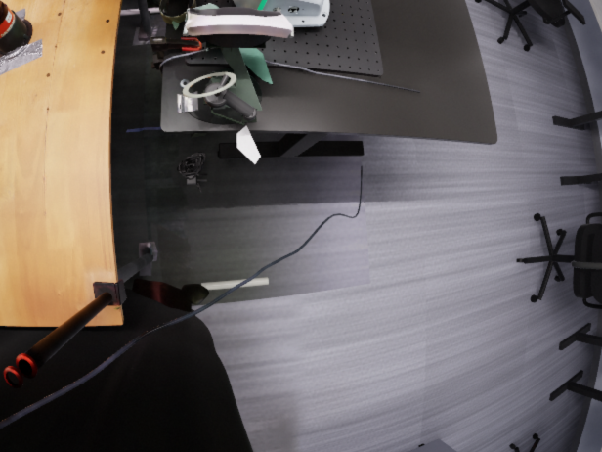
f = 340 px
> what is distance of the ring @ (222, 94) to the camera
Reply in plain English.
Roughly 0.552 m from the viewpoint.
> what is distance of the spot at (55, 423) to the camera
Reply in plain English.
Roughly 0.358 m from the viewpoint.
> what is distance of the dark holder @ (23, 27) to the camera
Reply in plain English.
Roughly 0.477 m from the viewpoint.
